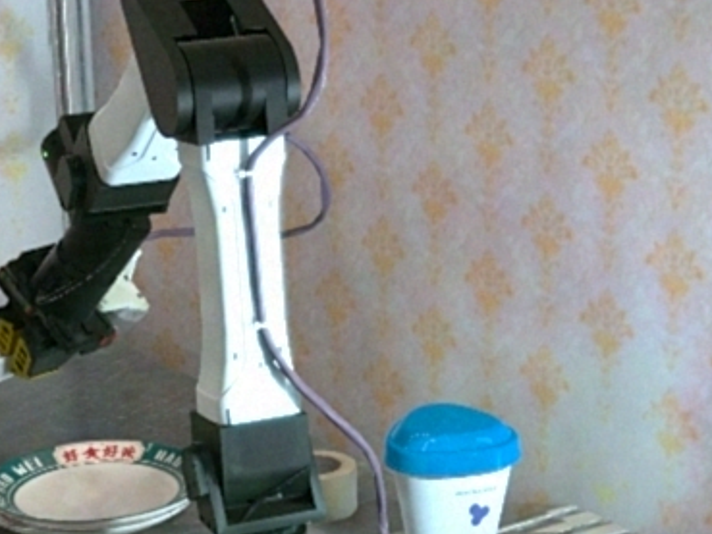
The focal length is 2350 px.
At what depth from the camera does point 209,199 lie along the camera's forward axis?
158.8 centimetres

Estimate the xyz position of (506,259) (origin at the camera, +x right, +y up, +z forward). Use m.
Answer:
(0.121, 0.006, 1.900)

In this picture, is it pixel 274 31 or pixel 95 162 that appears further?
pixel 95 162

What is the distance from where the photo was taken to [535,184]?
1.854 meters

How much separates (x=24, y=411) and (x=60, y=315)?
0.747 ft

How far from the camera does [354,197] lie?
2059 mm

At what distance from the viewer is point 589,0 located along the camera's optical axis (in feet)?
5.787

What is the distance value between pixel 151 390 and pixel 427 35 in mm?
452

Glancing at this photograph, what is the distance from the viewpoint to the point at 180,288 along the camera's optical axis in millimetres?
2325

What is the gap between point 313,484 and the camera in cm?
164.2

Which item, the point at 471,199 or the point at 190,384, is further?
the point at 190,384

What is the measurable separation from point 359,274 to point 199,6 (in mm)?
466

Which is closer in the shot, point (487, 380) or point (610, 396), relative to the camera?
point (610, 396)

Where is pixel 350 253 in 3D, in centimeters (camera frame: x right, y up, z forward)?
(-0.5, 1.2, 207.8)

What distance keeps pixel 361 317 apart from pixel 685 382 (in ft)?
1.338

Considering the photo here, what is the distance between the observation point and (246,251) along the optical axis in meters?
1.597

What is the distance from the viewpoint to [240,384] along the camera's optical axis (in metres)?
1.608
